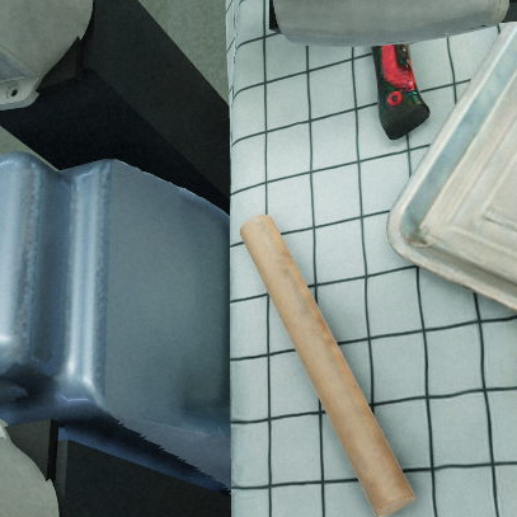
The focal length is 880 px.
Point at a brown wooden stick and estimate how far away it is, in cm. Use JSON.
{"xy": [385, 471], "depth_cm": 54.6}
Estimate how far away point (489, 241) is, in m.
0.590
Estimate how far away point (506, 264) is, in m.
0.579
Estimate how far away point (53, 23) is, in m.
0.826
